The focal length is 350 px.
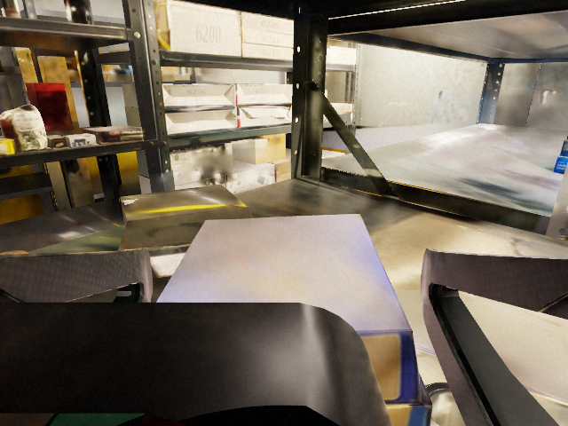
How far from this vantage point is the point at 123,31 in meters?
0.84

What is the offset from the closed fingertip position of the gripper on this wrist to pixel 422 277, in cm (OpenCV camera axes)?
(4.2, 0.2, 0.1)

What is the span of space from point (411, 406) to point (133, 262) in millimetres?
80

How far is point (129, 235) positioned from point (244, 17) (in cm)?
102.5

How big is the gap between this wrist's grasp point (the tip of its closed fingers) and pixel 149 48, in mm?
947

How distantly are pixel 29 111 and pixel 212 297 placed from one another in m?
0.88

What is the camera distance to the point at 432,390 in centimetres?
15.3

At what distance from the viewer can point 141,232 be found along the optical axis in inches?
9.84

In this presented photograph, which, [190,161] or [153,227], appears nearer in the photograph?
[153,227]

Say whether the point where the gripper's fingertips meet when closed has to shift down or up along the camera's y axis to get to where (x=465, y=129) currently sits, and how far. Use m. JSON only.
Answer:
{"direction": "up", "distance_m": 0.282}

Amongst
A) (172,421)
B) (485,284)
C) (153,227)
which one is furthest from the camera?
(153,227)

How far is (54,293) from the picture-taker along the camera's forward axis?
6.3cm

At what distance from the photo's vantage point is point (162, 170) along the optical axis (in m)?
0.98

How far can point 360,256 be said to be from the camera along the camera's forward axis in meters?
0.11

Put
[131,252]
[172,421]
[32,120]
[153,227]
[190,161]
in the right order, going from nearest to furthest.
1. [172,421]
2. [131,252]
3. [153,227]
4. [32,120]
5. [190,161]

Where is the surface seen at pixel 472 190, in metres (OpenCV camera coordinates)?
(0.255, -0.031, 0.472)

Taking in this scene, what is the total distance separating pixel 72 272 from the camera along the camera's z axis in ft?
0.22

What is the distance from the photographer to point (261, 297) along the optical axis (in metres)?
0.09

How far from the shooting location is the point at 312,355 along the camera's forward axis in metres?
0.02

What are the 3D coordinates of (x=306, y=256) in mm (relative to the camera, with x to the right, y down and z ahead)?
(7, 14, 112)

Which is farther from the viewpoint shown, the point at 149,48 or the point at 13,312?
the point at 149,48

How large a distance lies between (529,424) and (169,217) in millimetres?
247

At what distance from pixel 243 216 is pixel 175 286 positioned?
188 millimetres

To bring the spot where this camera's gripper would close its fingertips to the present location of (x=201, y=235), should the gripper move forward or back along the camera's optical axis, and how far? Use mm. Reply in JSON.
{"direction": "forward", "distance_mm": 25}

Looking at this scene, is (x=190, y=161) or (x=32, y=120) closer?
(x=32, y=120)

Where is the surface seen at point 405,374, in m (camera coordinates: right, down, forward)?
(0.029, 0.039, 0.083)

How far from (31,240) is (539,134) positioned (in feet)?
4.84
